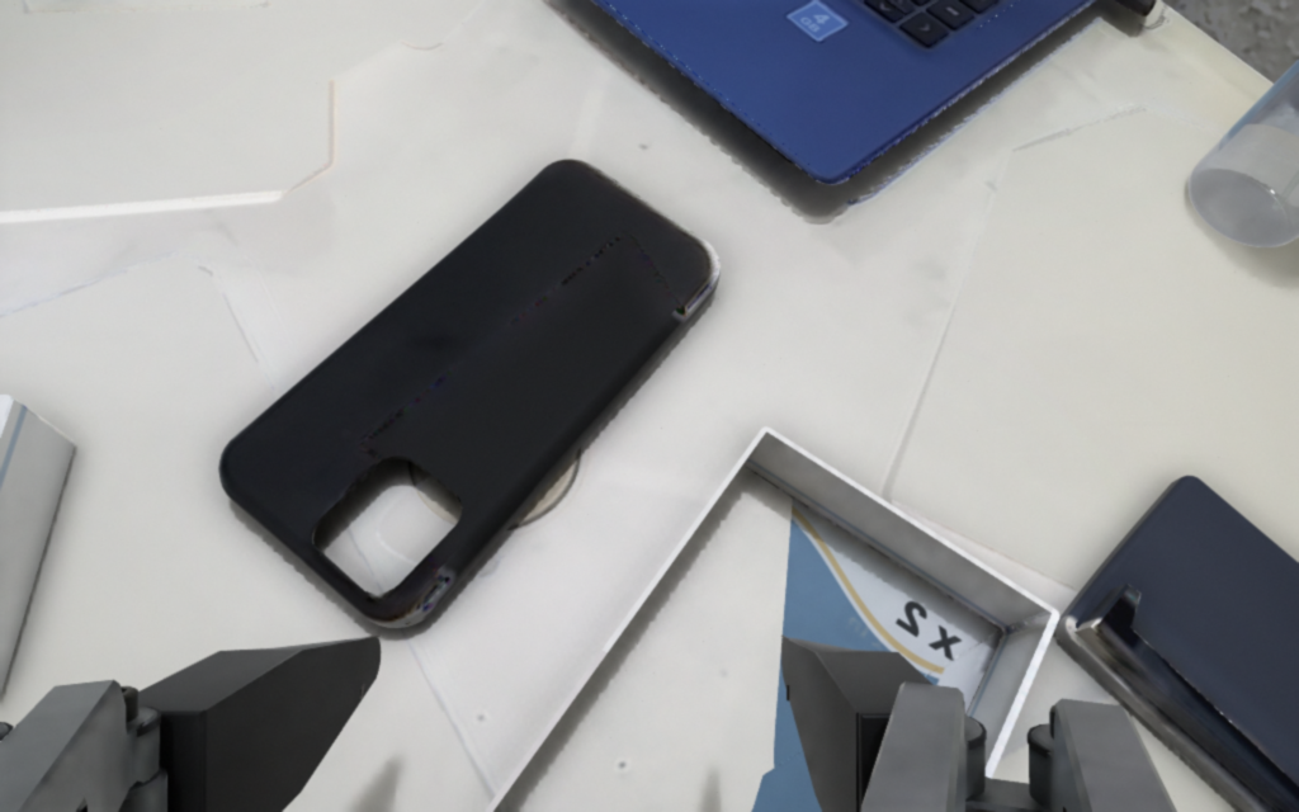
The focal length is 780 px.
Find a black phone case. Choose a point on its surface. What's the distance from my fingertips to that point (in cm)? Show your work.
Where the fingertips would meet: pixel (580, 640), depth ≈ 15.2 cm
Black phone case: pixel (514, 386), depth ≈ 22.9 cm
Forward = object depth - fingertip depth = 22.9 - 15.2 = 7.7 cm
Right of the fingertips ≈ -2.6 cm
Down from the fingertips ≈ -5.1 cm
Distance = √(forward² + right² + down²) = √(7.7² + (-2.6)² + (-5.1)²) = 9.6 cm
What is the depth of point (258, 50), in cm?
29.8
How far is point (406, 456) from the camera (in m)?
0.215
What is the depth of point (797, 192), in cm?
29.2
